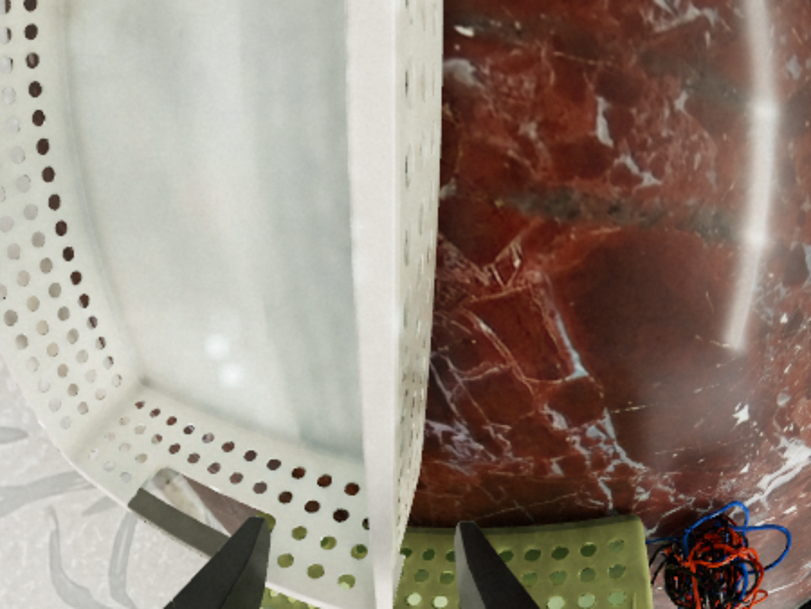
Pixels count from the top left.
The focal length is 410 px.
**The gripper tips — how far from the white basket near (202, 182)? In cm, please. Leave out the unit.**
13.7

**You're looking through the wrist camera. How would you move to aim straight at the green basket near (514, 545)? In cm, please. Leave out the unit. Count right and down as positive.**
+7.6, +10.8

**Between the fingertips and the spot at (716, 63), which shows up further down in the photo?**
the fingertips

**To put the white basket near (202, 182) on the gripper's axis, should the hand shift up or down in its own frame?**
up

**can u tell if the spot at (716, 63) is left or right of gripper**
right

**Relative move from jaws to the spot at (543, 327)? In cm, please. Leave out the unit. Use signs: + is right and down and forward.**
+6.3, -3.0, +6.0

